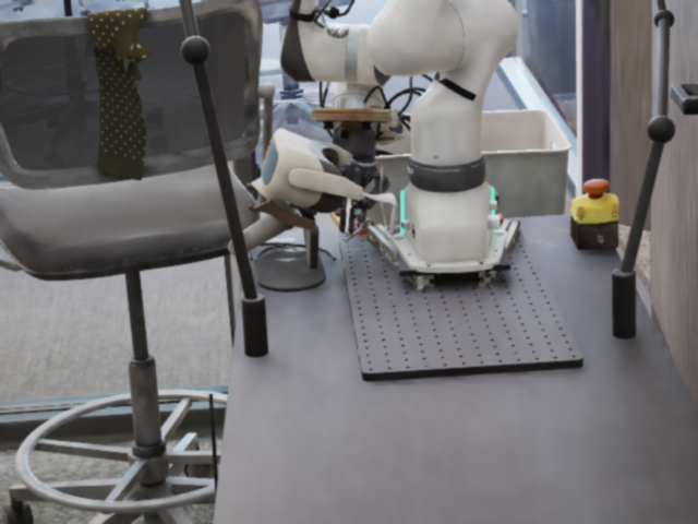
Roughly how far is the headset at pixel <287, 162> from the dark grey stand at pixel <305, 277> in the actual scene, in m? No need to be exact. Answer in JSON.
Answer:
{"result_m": 0.2}
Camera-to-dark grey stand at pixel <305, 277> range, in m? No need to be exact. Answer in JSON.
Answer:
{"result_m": 2.6}
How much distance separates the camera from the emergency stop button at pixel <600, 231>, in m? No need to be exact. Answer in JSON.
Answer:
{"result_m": 2.7}
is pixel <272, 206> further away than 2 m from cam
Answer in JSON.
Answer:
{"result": true}
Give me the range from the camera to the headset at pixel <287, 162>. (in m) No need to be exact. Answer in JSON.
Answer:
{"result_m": 2.6}
